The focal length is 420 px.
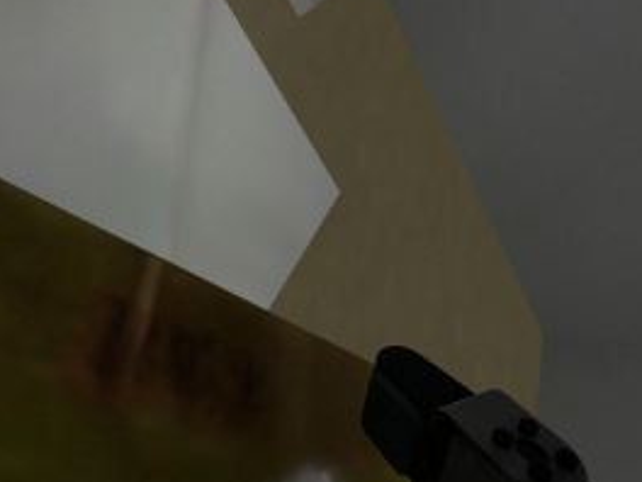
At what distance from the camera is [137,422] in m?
0.09

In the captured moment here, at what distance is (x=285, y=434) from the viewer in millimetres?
132

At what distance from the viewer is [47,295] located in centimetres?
7.9

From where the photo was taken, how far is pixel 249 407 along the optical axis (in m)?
0.12

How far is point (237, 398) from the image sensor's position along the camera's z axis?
119 millimetres

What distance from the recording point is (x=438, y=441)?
0.391 feet

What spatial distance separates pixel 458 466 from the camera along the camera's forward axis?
0.365 ft

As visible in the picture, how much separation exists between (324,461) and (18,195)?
121mm

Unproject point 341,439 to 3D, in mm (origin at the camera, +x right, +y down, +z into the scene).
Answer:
(3, 68, 156)

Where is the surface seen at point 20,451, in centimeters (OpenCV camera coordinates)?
(-5.5, 3.8, 6.8)

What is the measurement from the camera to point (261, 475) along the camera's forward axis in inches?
4.65

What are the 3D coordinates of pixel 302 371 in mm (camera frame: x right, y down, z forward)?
(-10, 44, 149)

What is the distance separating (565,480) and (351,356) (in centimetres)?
8.7

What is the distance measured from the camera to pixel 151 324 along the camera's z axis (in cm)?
10.1
